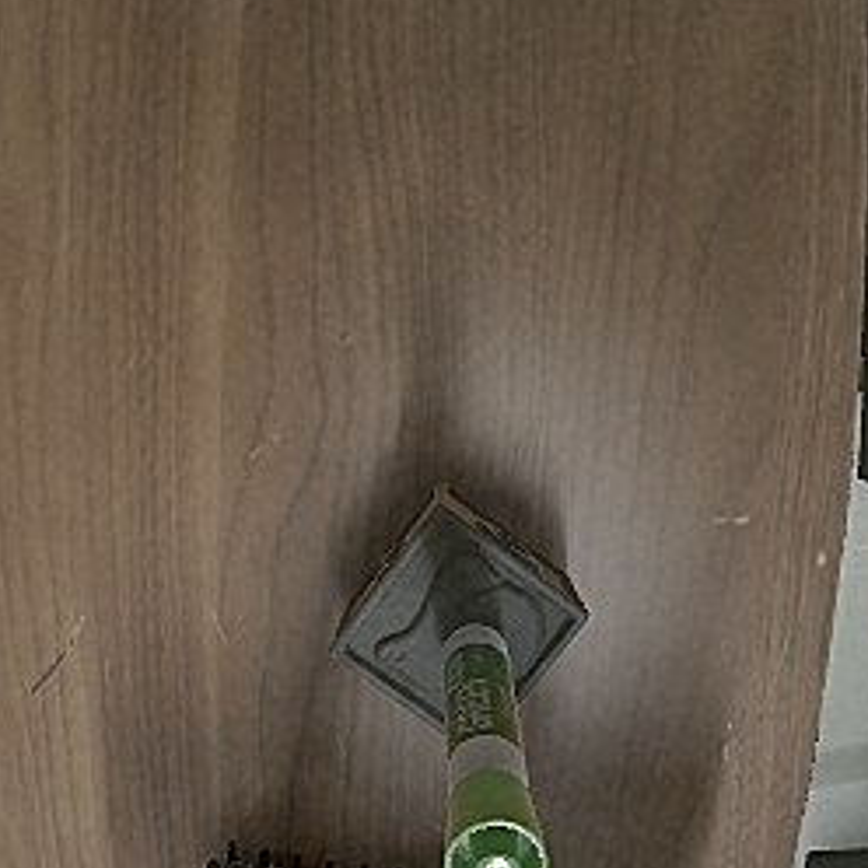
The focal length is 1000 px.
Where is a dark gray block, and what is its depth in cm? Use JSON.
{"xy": [421, 586], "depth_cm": 28.0}
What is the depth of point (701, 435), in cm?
32.2
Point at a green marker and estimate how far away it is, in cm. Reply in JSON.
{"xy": [474, 684], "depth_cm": 22.9}
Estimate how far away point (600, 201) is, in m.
0.309
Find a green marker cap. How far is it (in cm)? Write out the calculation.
Location: (481, 841)
Endpoints: (445, 838), (542, 838)
Size in the image = 542 - 445 = 97 px
Real size: about 1.6 cm
Depth = focal length * real size / size in the image = 1000 * 1.6 / 97 = 16.5 cm
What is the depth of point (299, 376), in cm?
32.0
